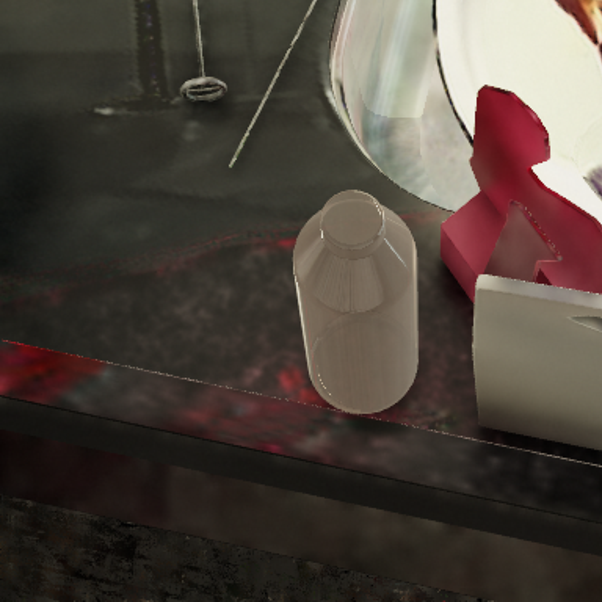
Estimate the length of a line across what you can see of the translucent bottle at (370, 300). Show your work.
Actual span ≈ 5.0 cm
Opposite edges: (298, 302), (416, 300)
Apparent span = √((416 − 298)² + (302 − 300)²) = 118 px
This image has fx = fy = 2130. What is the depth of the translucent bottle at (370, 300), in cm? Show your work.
Distance from the camera = focal length × actual span / apparent span = 2130 × 5.0 / 118 = 90.3 cm
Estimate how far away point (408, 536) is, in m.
1.144
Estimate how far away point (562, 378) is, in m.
0.844
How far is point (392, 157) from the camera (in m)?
1.192
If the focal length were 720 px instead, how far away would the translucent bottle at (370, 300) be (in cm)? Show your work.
Distance from the camera = focal length × actual span / apparent span = 720 × 5.0 / 118 = 30.5 cm
